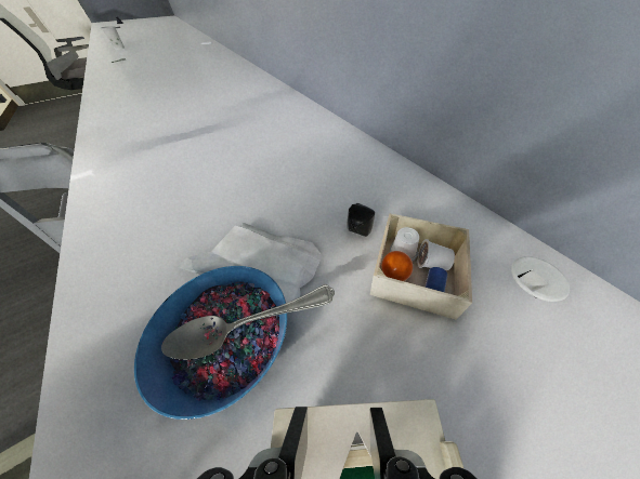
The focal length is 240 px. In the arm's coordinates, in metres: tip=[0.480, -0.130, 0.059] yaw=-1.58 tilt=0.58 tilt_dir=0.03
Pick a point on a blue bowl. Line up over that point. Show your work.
Blue bowl: pixel (159, 386)
Spot straight below the gripper: (341, 427)
Offset right in the picture: about -0.207 m
Offset up in the picture: about 0.038 m
Picture right, in the arm's axes = (cos(yaw), sin(yaw)) = (cos(-1.58), sin(-1.58)) = (-0.009, -1.000)
Picture up, in the arm's axes = (-sin(yaw), cos(yaw)) = (1.000, -0.009)
Move = offset right * picture right + offset up * picture up = -0.207 * (-0.009, -1.000) + 0.038 * (1.000, -0.009) = (0.040, 0.207) m
Goal = tip + move = (0.480, -0.130) + (0.040, 0.207) = (0.520, 0.077) m
Distance to move = sqrt(0.040^2 + 0.207^2) = 0.211 m
Already lined up (within 0.02 m)? 0.211 >= 0.02, so no
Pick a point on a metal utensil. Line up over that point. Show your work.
Metal utensil: pixel (175, 341)
Spot straight below the gripper: (341, 427)
Offset right in the picture: about -0.207 m
Offset up in the picture: about 0.084 m
Picture right, in the arm's axes = (cos(yaw), sin(yaw)) = (cos(-1.58), sin(-1.58)) = (-0.009, -1.000)
Picture up, in the arm's axes = (-sin(yaw), cos(yaw)) = (1.000, -0.009)
Move = offset right * picture right + offset up * picture up = -0.207 * (-0.009, -1.000) + 0.084 * (1.000, -0.009) = (0.086, 0.206) m
Goal = tip + move = (0.480, -0.130) + (0.086, 0.206) = (0.566, 0.076) m
Distance to move = sqrt(0.086^2 + 0.206^2) = 0.223 m
Already lined up (within 0.02 m)? 0.223 >= 0.02, so no
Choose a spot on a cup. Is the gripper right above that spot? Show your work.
Cup: pixel (436, 254)
Spot straight below the gripper: (341, 427)
Offset right in the picture: about 0.152 m
Offset up in the picture: about 0.211 m
Picture right, in the arm's axes = (cos(yaw), sin(yaw)) = (cos(-1.58), sin(-1.58)) = (-0.009, -1.000)
Picture up, in the arm's axes = (-sin(yaw), cos(yaw)) = (1.000, -0.009)
Move = offset right * picture right + offset up * picture up = 0.152 * (-0.009, -1.000) + 0.211 * (1.000, -0.009) = (0.210, -0.154) m
Goal = tip + move = (0.480, -0.130) + (0.210, -0.154) = (0.690, -0.284) m
Distance to move = sqrt(0.210^2 + (-0.154)^2) = 0.260 m
Lined up (within 0.02 m)? 0.260 >= 0.02, so no
